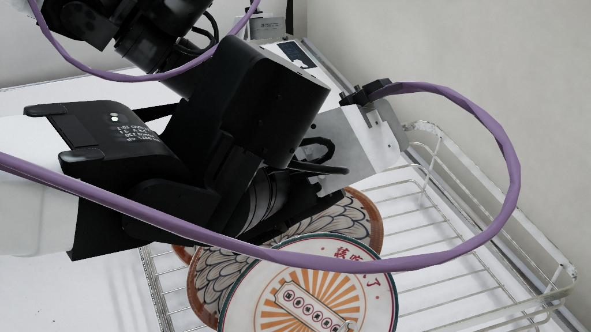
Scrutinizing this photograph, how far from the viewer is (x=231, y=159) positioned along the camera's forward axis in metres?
0.394

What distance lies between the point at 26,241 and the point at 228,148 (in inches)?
4.72

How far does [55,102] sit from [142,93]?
5.56 inches

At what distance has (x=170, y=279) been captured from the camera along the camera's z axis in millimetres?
807

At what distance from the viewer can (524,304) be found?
0.639 meters

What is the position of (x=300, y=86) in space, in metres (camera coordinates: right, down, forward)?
(0.003, -0.045, 0.388)

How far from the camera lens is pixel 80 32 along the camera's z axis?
69.8 centimetres

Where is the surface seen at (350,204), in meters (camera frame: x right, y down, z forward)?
(0.054, 0.038, 0.673)

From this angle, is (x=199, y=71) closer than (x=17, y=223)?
No

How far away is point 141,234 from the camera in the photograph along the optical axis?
354 millimetres

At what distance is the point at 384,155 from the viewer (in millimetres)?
483

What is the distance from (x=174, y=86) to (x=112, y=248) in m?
0.418

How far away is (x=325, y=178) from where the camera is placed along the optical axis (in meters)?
0.497

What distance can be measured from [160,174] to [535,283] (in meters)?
0.631

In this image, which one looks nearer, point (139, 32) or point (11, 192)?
point (11, 192)

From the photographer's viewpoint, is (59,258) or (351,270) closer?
(351,270)

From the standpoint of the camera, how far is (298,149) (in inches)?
19.74
